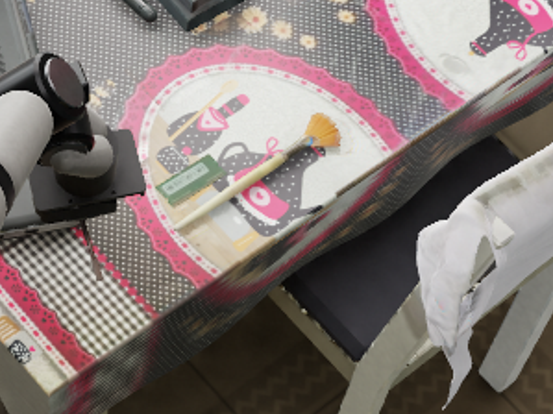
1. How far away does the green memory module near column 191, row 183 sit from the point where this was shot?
1.91 m
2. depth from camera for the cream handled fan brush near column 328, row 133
1.96 m
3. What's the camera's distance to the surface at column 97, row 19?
2.00 m
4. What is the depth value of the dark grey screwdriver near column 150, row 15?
1.99 m
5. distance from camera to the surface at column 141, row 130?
1.94 m
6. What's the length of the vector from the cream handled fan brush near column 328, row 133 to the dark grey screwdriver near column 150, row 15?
0.23 m
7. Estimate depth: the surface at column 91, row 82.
1.96 m
